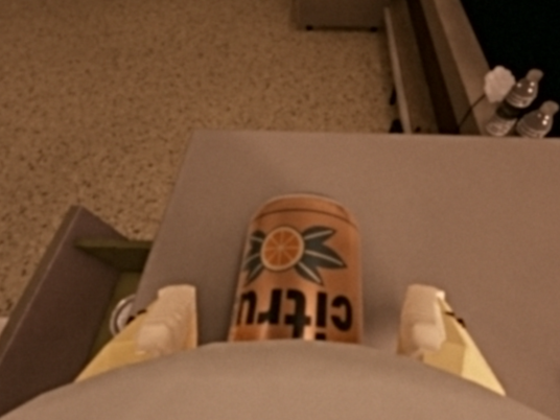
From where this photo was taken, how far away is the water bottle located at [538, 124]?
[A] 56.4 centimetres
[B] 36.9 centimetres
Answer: [A] 56.4 centimetres
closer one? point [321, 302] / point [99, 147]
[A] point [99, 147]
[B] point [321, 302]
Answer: [B] point [321, 302]
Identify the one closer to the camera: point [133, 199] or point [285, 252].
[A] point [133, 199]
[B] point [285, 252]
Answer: [B] point [285, 252]
